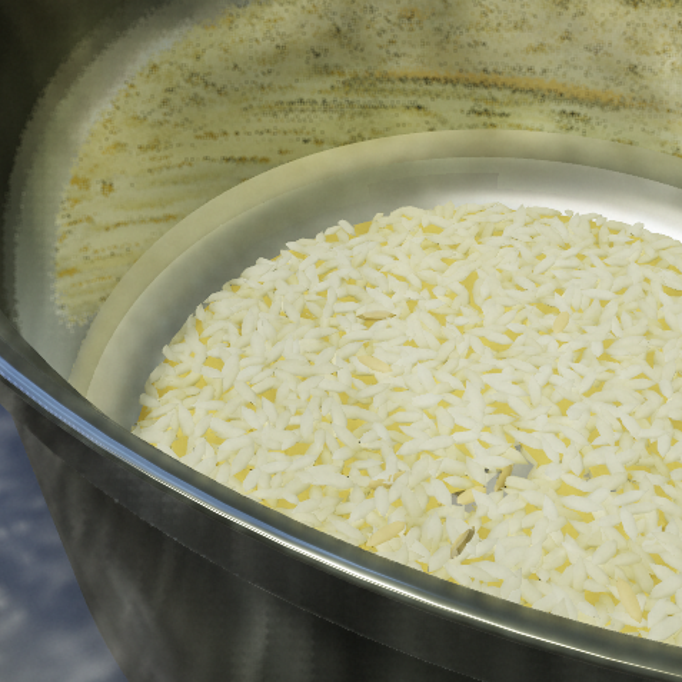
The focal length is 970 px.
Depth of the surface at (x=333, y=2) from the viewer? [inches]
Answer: Approx. 7.4 inches.
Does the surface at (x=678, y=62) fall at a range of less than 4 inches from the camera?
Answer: Nope.
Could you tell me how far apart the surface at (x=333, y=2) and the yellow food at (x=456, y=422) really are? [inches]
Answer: Approx. 3.2 inches.
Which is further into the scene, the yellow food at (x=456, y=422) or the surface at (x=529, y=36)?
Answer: The surface at (x=529, y=36).
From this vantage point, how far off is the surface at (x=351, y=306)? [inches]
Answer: Approx. 7.6 inches.
